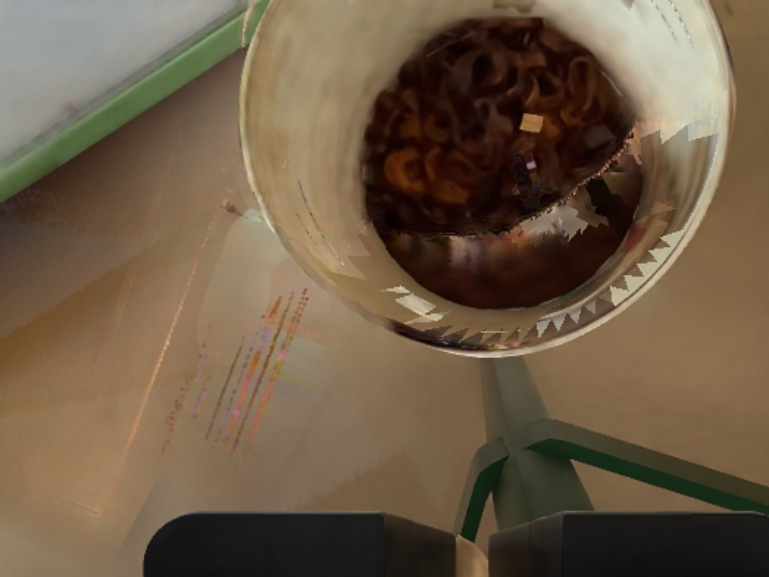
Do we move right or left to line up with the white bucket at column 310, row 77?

left

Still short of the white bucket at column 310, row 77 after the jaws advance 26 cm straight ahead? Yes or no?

Yes

